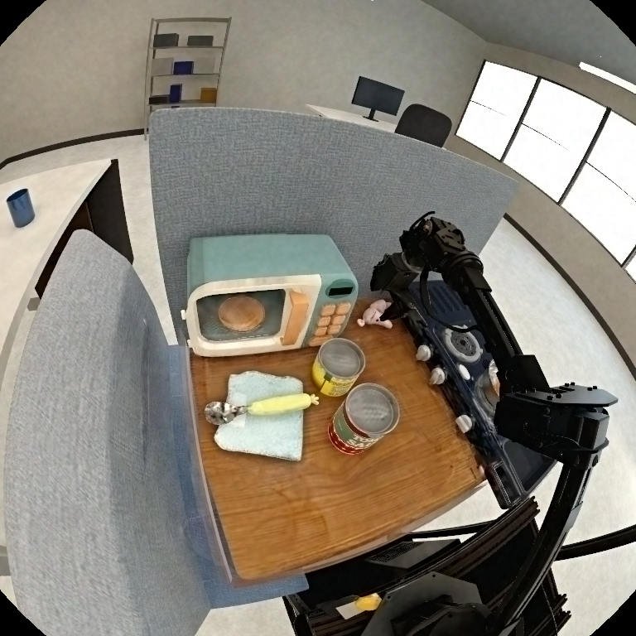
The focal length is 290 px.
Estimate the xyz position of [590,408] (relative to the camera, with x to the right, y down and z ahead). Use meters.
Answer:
(0.182, 0.061, 0.125)

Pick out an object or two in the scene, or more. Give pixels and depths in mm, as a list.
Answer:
- pink plush toy (377, 311): 509 mm
- blue cylindrical container (18, 207): 449 mm
- spoon (281, 402): 353 mm
- light blue towel (268, 441): 330 mm

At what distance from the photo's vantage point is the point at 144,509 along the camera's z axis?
0.256 meters

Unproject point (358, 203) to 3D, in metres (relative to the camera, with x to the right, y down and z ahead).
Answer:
(0.061, -0.174, 0.411)

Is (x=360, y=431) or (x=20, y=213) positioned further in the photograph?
(x=20, y=213)

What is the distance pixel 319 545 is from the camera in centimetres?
26.4

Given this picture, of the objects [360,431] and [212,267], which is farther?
[212,267]

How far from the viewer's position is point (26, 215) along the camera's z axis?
19.23 inches

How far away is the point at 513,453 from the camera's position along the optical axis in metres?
0.381

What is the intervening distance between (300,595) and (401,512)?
24.14 inches

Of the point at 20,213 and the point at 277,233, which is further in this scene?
the point at 20,213

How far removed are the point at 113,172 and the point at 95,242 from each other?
40.75 inches

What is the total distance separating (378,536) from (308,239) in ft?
1.329

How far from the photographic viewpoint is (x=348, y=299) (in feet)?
1.246

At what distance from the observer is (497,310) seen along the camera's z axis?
0.773ft

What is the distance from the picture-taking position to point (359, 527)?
0.941 ft

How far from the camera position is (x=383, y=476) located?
33.9cm

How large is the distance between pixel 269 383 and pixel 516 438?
31.3 cm
